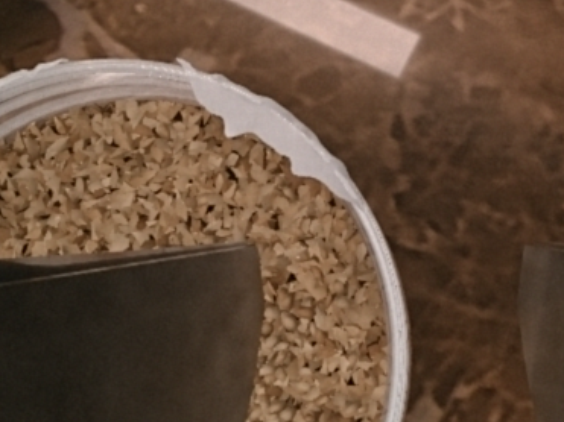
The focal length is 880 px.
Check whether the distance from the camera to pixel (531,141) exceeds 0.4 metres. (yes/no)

No

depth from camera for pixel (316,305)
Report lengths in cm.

Roughly 14.0 centimetres.

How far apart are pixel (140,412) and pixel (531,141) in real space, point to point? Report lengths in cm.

That's roughly 15.9 centimetres.

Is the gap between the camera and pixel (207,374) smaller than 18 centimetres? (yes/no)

Yes

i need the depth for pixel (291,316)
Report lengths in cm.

I'd say 14.0 centimetres.

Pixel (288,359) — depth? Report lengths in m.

0.140 metres or so.

